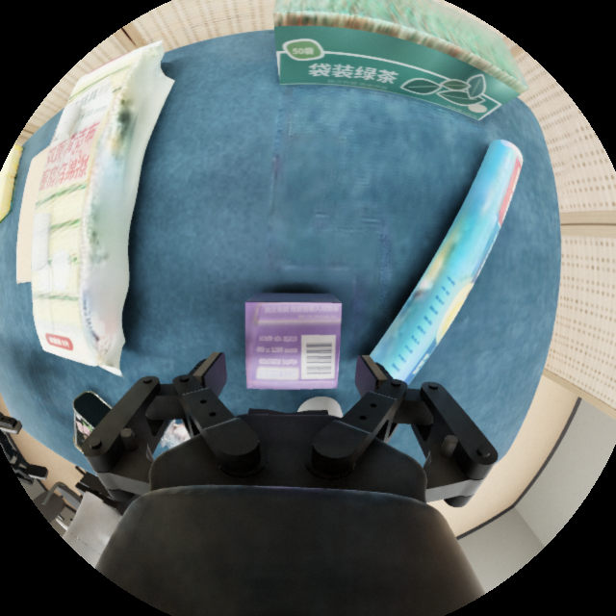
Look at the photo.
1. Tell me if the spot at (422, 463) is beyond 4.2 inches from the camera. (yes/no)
Yes.
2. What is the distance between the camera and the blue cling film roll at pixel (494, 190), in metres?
0.146 metres.
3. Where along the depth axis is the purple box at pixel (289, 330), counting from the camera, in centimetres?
15.9 centimetres.
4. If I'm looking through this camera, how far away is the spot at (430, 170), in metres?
0.180 metres.
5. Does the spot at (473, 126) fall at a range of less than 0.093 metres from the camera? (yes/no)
No.
